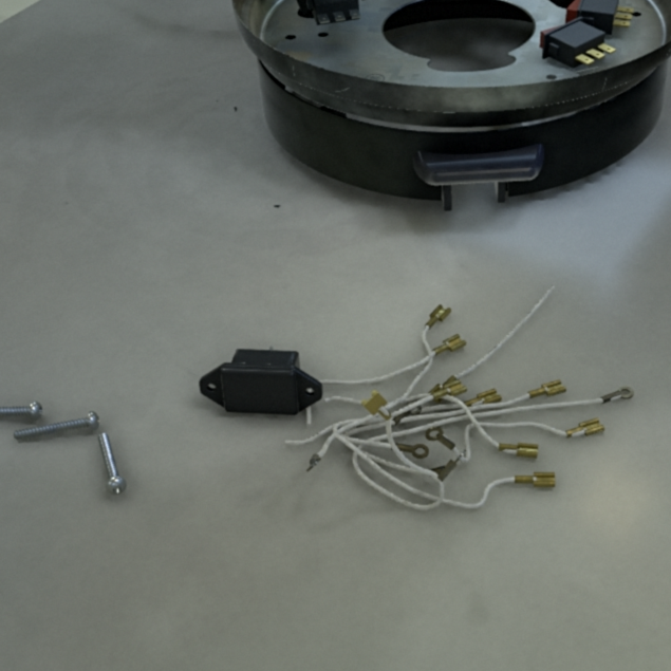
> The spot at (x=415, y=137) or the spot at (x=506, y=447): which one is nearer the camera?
the spot at (x=506, y=447)
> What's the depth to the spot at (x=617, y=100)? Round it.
approx. 24 inches
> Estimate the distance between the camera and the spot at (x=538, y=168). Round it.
approx. 23 inches
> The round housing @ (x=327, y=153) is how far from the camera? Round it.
approx. 25 inches
